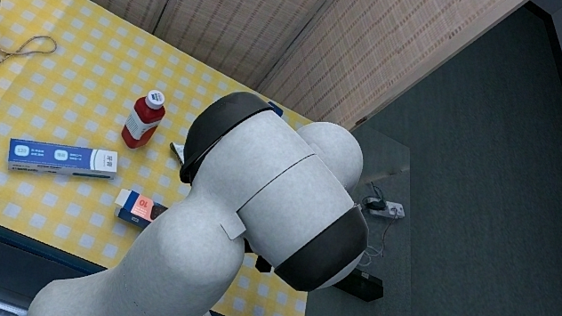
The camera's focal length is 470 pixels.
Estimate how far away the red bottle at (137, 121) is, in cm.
109.7
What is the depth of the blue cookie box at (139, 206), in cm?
105.0
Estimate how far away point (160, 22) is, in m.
1.762
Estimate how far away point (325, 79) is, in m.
1.620
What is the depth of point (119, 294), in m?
0.496
